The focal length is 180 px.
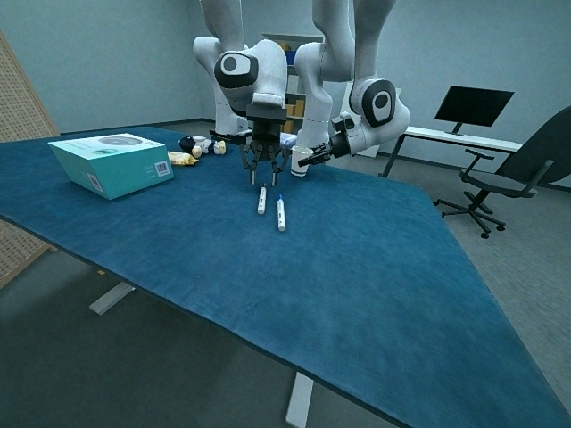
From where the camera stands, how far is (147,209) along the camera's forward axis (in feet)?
1.30

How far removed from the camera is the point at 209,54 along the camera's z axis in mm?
789

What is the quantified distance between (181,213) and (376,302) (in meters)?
0.41

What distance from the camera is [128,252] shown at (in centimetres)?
29.6

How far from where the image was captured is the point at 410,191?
64.1cm

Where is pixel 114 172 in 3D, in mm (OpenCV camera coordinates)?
(-379, -92, 398)

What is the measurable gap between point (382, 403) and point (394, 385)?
0.080 feet

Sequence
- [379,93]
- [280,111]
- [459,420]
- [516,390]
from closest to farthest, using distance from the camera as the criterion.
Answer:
[459,420], [516,390], [280,111], [379,93]

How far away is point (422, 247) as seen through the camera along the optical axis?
0.39 m

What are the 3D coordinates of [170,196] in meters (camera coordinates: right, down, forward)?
(-0.285, -0.043, 0.446)

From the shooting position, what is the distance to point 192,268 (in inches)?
11.17

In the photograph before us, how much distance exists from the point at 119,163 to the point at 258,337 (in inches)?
18.34

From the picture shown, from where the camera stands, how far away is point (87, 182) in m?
0.41

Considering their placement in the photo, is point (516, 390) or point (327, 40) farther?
point (327, 40)

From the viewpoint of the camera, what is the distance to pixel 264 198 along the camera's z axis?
0.46m

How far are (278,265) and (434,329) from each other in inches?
9.25

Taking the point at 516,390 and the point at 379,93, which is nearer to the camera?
the point at 516,390
